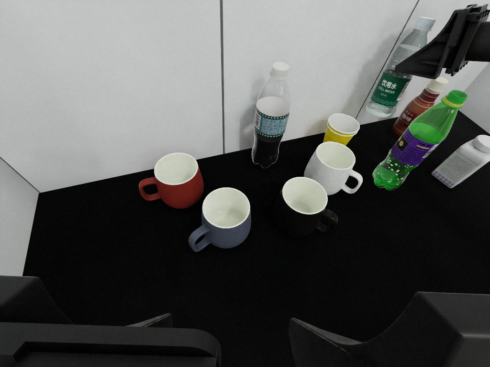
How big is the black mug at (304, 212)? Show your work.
Real size ≈ 11.1 cm
Edges: (299, 176), (307, 234)
Size in the image = √((307 - 299)² + (234 - 176)²) = 59 px
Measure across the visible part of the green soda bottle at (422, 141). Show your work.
Real size ≈ 6.2 cm
Edges: (407, 127), (432, 150)
Size in the image = √((432 - 407)² + (150 - 127)²) = 34 px
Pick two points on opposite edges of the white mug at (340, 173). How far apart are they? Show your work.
Real size ≈ 12.0 cm
Edges: (313, 152), (358, 188)
Size in the image = √((358 - 313)² + (188 - 152)²) = 58 px
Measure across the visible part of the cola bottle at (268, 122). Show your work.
Real size ≈ 6.6 cm
Edges: (254, 120), (286, 125)
Size in the image = √((286 - 254)² + (125 - 120)²) = 32 px
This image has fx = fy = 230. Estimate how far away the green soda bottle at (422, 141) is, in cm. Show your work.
Distance = focal length × real size / size in the image = 230 × 6.2 / 34 = 41.9 cm
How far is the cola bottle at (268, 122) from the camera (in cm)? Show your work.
Distance = focal length × real size / size in the image = 230 × 6.6 / 32 = 47.4 cm
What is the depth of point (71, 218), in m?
0.459
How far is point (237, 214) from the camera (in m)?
0.476
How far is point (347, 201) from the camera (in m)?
0.523
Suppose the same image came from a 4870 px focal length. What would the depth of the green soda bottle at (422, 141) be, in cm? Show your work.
Distance = focal length × real size / size in the image = 4870 × 6.2 / 34 = 888.1 cm
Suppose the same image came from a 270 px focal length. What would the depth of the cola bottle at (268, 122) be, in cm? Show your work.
Distance = focal length × real size / size in the image = 270 × 6.6 / 32 = 55.7 cm
